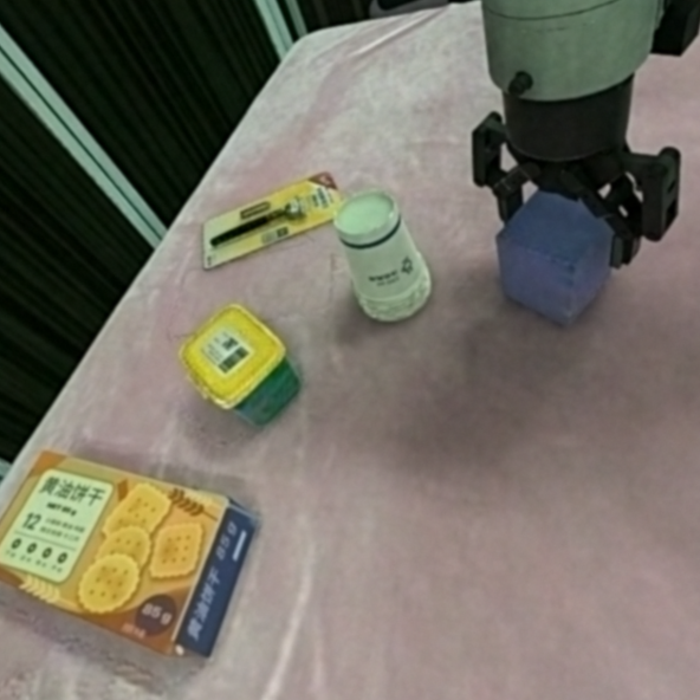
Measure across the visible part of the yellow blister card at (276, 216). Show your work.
Physical span ~ 18.8 cm
Endpoints: (202, 248), (338, 191)
Span in the image = sqrt((338 - 202)**2 + (248 - 191)**2) = 147 px
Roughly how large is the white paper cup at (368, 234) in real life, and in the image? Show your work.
Physical span ~ 10.5 cm
Endpoints: (349, 196), (401, 300)
Span in the image = sqrt((401 - 349)**2 + (300 - 196)**2) = 116 px
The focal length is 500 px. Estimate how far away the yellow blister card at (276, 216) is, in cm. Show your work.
Distance = focal length * physical span / span in the image = 500 * 18.8 / 147 = 63.9 cm
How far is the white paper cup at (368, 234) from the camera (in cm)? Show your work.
Distance = focal length * physical span / span in the image = 500 * 10.5 / 116 = 45.3 cm
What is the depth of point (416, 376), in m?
0.432
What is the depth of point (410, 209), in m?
0.568
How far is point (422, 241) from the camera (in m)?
0.531
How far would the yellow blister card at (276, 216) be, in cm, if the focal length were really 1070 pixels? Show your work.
Distance = focal length * physical span / span in the image = 1070 * 18.8 / 147 = 136.8 cm
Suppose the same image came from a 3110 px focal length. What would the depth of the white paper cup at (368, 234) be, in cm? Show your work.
Distance = focal length * physical span / span in the image = 3110 * 10.5 / 116 = 281.5 cm
